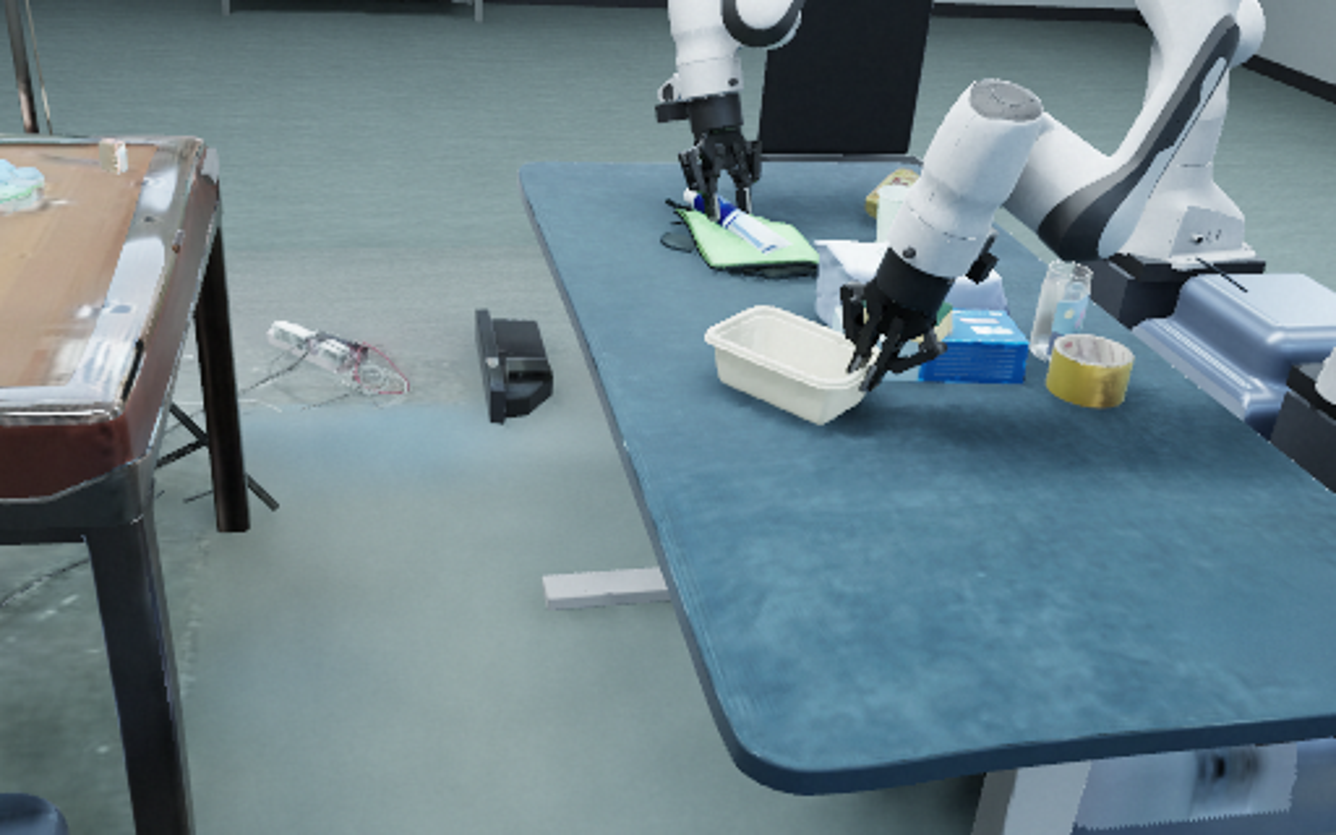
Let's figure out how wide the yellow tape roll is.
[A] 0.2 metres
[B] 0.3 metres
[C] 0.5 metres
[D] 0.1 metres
D
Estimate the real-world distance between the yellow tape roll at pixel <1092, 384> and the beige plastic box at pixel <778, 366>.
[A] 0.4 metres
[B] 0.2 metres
A
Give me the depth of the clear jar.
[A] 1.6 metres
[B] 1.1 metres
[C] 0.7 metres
A
